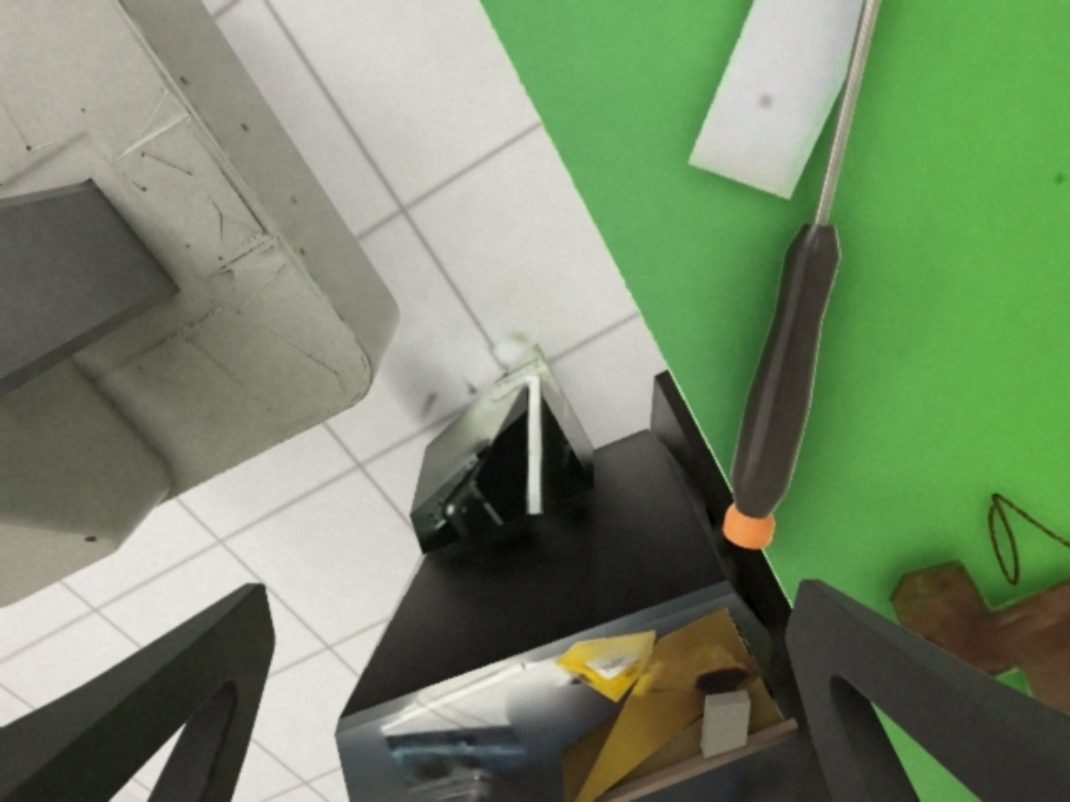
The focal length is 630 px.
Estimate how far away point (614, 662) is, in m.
0.501
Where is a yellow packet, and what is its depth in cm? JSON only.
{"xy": [621, 664], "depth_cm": 50.3}
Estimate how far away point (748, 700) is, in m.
0.455
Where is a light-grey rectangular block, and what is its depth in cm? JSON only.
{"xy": [716, 732], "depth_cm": 46.8}
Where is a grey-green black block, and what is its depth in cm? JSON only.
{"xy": [545, 448], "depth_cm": 80.0}
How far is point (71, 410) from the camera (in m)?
0.630
